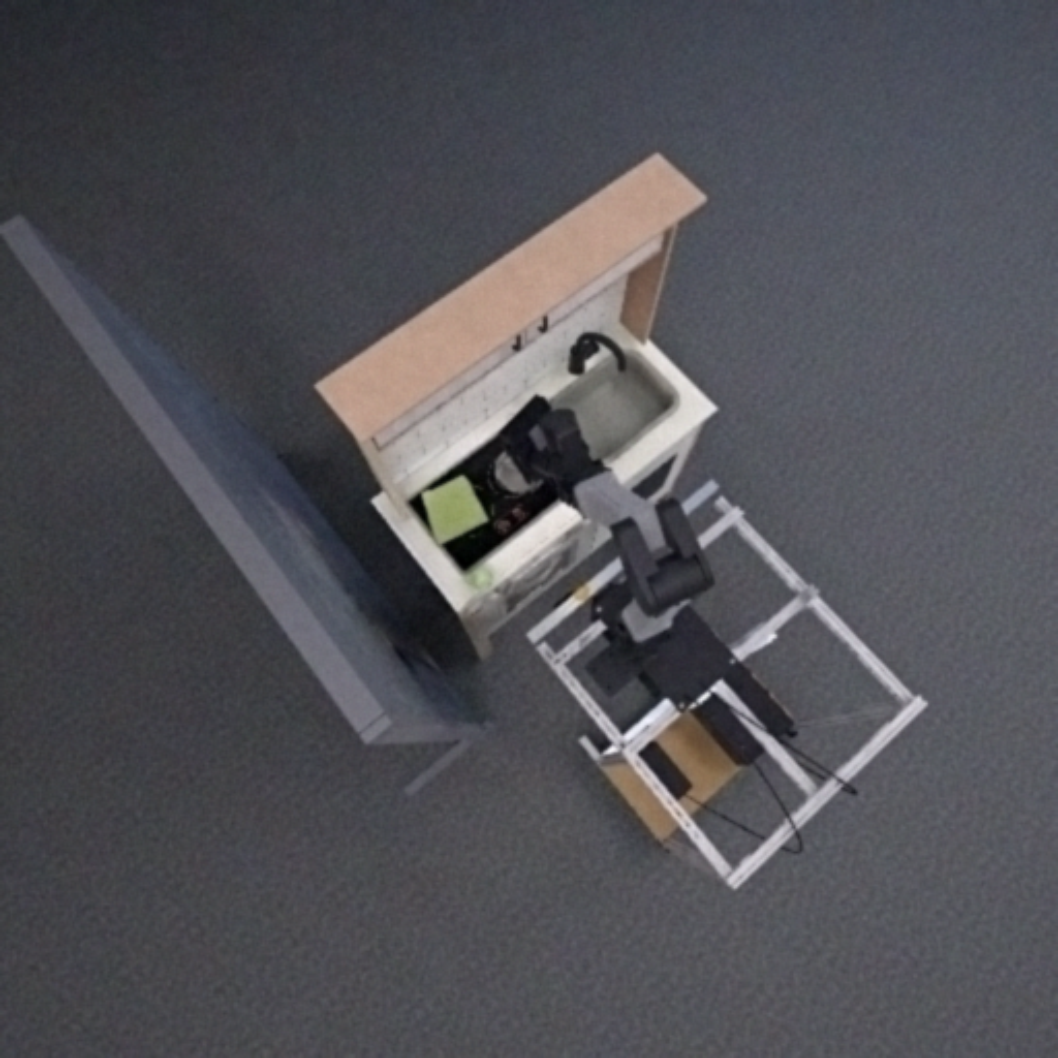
Question: To pick up the green cloth, how wide is it across?
A) 0.19 m
B) 0.10 m
Answer: B

Question: How far does the oven door @ x=494, y=610 lie from the point of view of this shot?
A) 1.56 m
B) 2.43 m
C) 1.00 m
D) 3.79 m
Answer: A

